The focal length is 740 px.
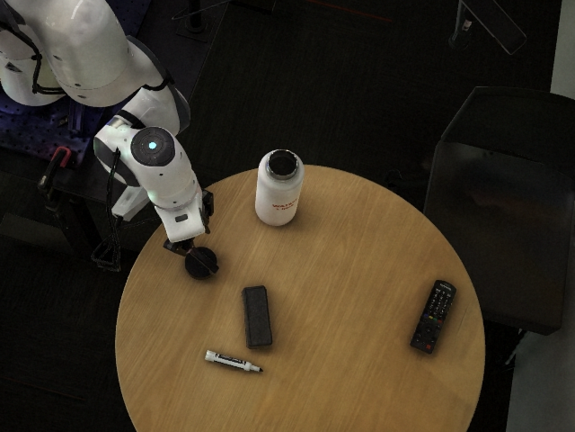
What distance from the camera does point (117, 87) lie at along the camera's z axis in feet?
3.342

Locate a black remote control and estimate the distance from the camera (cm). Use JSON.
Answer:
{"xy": [438, 296], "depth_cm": 156.1}

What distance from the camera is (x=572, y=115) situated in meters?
1.729

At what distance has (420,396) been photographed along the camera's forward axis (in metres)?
1.507

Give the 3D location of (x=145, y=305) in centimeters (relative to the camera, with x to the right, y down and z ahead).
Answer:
(-29.3, 18.5, 153.4)

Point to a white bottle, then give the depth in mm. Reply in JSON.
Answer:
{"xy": [270, 193], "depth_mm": 1454}

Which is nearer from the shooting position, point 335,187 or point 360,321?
point 360,321

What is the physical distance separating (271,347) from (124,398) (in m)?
0.309

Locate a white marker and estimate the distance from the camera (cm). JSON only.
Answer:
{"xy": [213, 357], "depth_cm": 148.8}

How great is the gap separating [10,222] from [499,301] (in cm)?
142.7

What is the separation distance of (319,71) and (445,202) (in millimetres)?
825

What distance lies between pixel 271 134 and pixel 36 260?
0.849m

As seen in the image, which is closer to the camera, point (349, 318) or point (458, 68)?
point (349, 318)

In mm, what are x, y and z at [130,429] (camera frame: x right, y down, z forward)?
(-445, 605, 2099)

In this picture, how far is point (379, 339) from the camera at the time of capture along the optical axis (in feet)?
5.064

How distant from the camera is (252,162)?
2.431 m

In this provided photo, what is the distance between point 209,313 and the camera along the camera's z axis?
5.044ft

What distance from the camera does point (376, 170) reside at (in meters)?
2.453

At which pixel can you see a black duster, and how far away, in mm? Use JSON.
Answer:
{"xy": [254, 295], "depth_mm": 1529}

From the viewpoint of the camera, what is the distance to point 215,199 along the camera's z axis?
1.630 meters
